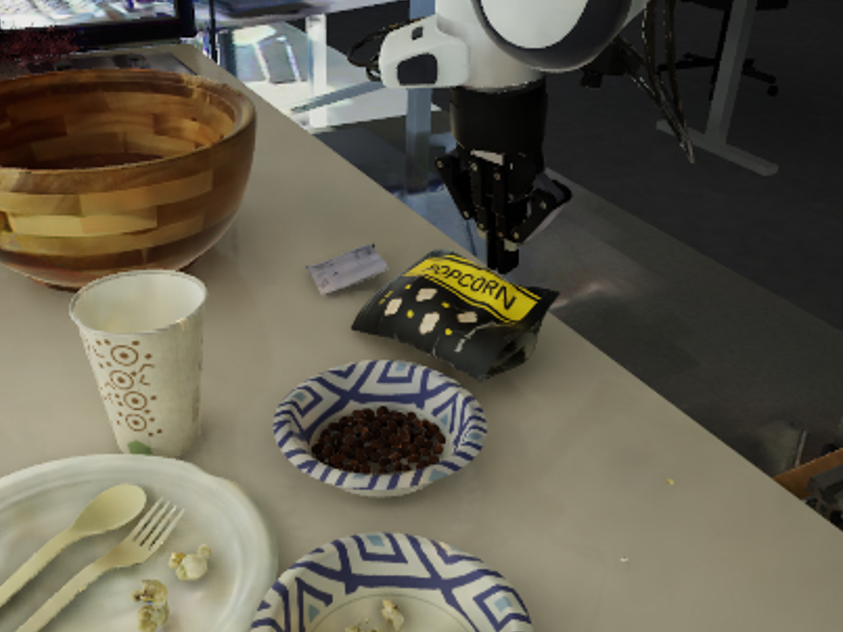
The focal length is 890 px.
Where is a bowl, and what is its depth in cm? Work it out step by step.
Location: (329, 394)
Edges: (274, 427), (486, 427)
Apparent size = 486 - 274 = 212 px
Actual size ≈ 14.7 cm
Distance from the camera = focal length × actual size / apparent size = 890 × 14.7 / 212 = 61.7 cm
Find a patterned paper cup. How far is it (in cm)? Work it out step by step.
Location: (147, 350)
Edges: (89, 360), (202, 365)
Apparent size = √((202 - 89)² + (365 - 360)²) = 113 px
Actual size ≈ 7.3 cm
Distance from the camera = focal length × actual size / apparent size = 890 × 7.3 / 113 = 57.5 cm
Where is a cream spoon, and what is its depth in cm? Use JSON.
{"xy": [93, 520], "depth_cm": 57.5}
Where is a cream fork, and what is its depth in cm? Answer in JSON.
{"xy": [42, 618], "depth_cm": 50.1}
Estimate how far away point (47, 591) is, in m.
0.530
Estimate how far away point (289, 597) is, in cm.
49.2
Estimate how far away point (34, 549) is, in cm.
55.8
